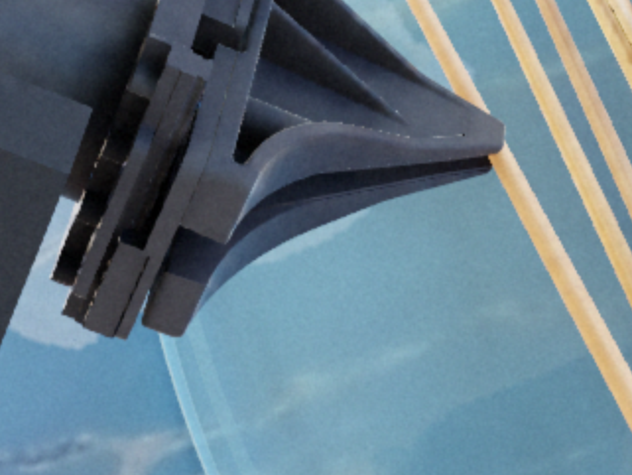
Prompt: How far does the camera sit from the spot at pixel (6, 361)?
Response: About 0.729 meters.

Prompt: Camera-to-spot at pixel (89, 418) range?
Response: About 0.701 meters.

Prompt: i need the depth for the spot at pixel (81, 314)
Response: About 0.555 meters.

Prompt: Camera distance of the spot at pixel (71, 359)?
Response: About 0.718 meters.

Prompt: What is the depth value of the spot at pixel (99, 95)?
Response: About 0.540 meters.

Prompt: Find the depth of the spot at pixel (424, 144).
Response: About 0.588 meters.

